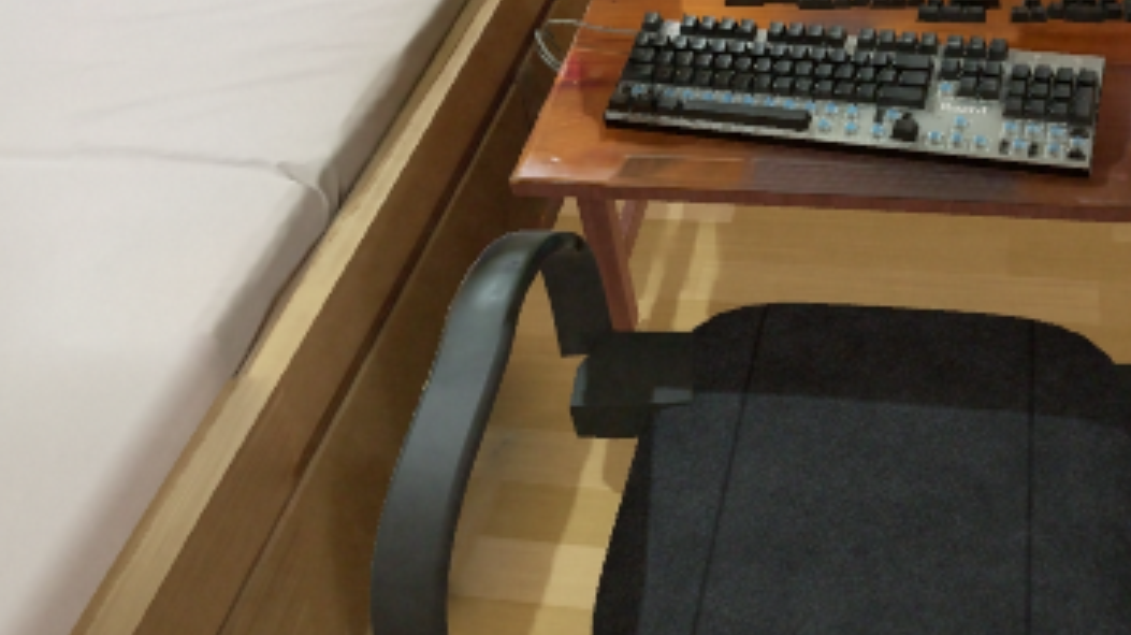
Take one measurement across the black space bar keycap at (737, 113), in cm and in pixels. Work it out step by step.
True size ≈ 11.9 cm
Edge pixels: (683, 108), (811, 121)
Size in the image = √((811 - 683)² + (121 - 108)²) = 129 px
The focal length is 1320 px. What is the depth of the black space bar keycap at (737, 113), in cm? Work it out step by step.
Depth = focal length × true size / size in the image = 1320 × 11.9 / 129 = 121.8 cm
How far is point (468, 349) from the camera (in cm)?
104.0
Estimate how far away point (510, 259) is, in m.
1.140
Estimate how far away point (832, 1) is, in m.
1.360
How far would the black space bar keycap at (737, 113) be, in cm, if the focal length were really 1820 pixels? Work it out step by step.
Depth = focal length × true size / size in the image = 1820 × 11.9 / 129 = 167.9 cm
